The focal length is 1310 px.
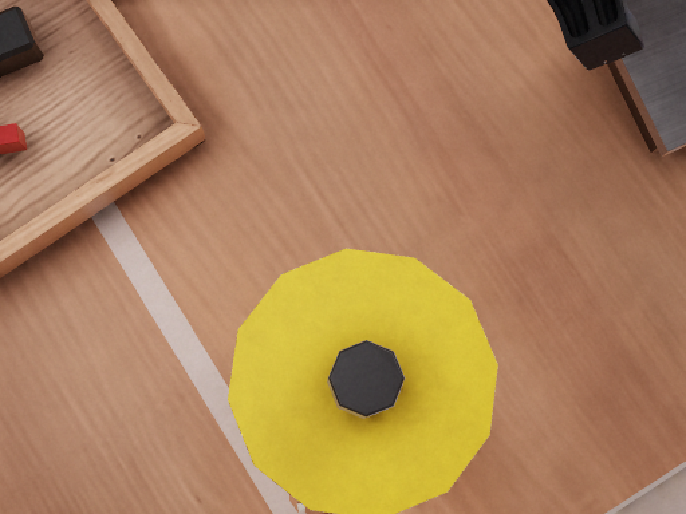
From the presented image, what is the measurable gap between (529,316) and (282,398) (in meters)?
0.207

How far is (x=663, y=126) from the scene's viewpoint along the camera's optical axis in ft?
1.764

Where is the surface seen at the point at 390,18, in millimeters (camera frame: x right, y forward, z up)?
(21, 584, 107)

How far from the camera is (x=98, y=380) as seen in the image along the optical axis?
558mm

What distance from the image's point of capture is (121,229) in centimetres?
56.7

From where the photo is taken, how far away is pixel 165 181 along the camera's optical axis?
0.571m

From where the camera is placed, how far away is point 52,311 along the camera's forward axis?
56.2 centimetres

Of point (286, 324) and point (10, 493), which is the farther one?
point (10, 493)

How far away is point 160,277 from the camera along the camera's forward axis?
564mm

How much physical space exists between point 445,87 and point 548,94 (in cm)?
4.6

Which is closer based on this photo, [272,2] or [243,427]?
[243,427]

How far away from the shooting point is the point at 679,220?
57.4 cm

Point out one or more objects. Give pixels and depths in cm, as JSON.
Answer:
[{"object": "yellow cylinder", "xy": [347, 350], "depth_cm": 36.5}]

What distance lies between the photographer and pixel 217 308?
1.848 ft

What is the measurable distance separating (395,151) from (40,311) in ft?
0.554

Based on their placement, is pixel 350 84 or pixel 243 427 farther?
pixel 350 84

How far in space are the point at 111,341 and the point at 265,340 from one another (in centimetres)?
19.0

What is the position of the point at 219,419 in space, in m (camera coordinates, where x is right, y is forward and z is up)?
(-0.053, 0.556, -0.069)
